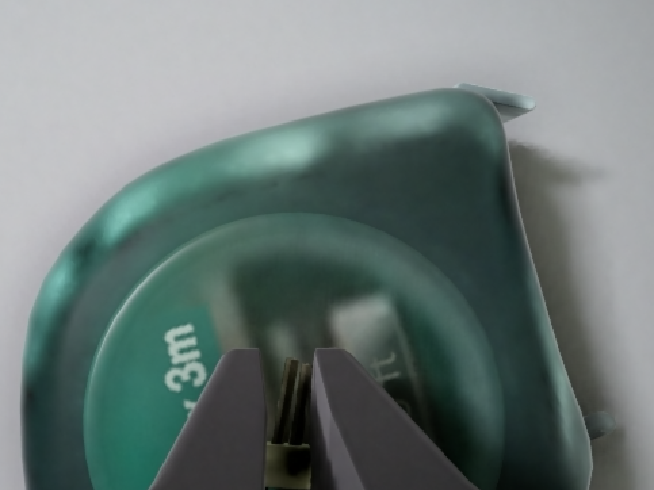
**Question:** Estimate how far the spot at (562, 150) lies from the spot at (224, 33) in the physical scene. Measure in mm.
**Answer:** I'd say 47 mm.

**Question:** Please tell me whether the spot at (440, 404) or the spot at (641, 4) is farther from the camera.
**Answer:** Farther: the spot at (641, 4)

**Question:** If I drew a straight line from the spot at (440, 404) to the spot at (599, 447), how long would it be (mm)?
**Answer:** My estimate is 45 mm.

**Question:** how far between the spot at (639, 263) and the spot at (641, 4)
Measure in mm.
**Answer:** Somewhere around 34 mm.

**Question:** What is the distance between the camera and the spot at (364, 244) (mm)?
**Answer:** Looks like 133 mm.

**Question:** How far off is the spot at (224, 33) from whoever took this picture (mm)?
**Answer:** The spot at (224, 33) sits about 167 mm away.

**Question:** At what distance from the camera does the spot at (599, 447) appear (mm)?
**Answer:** Roughly 171 mm from the viewpoint.

